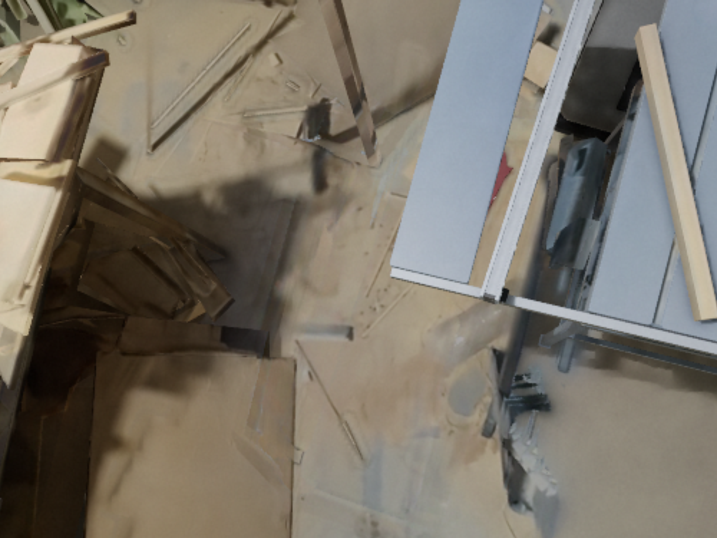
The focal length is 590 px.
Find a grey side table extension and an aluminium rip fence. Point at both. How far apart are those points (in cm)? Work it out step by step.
Grey side table extension: pixel (476, 72), depth ≈ 98.4 cm
Aluminium rip fence: pixel (570, 55), depth ≈ 90.0 cm
Gap across the image ≈ 11.9 cm
Depth gap = 98.4 − 90.0 = 8.4 cm
Straight-line distance = √(gap across the image² + depth gap²) = √(11.9² + 8.4²) = 14.6 cm
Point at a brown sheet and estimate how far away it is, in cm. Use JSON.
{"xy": [200, 465], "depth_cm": 163.1}
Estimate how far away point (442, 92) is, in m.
0.994
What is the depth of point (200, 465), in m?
1.631
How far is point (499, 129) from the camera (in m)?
0.964
